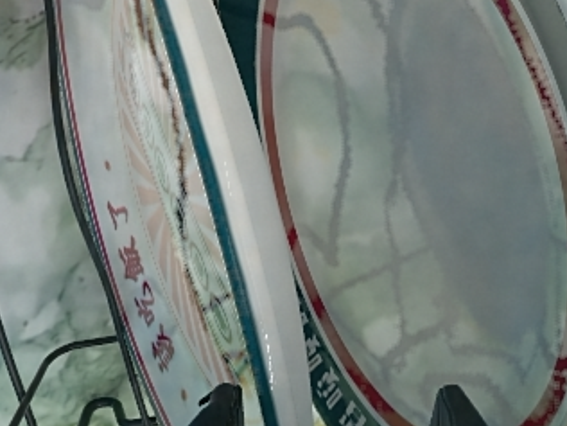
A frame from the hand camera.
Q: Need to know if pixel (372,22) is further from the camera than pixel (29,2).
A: no
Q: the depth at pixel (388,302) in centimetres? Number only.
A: 17.0
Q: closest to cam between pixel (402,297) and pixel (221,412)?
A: pixel (221,412)
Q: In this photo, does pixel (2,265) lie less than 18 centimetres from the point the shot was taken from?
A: no
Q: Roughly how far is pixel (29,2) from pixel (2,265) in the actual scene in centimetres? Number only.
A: 9.9
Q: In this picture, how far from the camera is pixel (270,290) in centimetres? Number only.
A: 7.1
